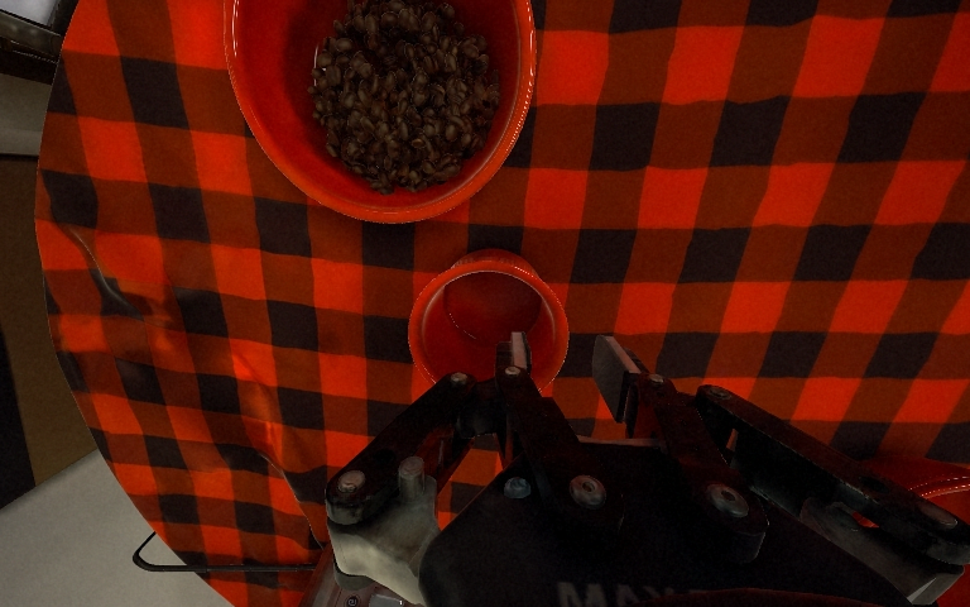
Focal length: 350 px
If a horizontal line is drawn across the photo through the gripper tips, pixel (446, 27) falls above it.
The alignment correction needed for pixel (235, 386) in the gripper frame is 26.4 cm to the left and 9.6 cm down.
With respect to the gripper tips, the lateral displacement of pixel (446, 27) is 6.2 cm to the left.
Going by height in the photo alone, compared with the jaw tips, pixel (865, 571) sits lower.
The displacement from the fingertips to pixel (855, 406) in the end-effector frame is 26.7 cm to the right, 9.7 cm down and 10.7 cm forward.
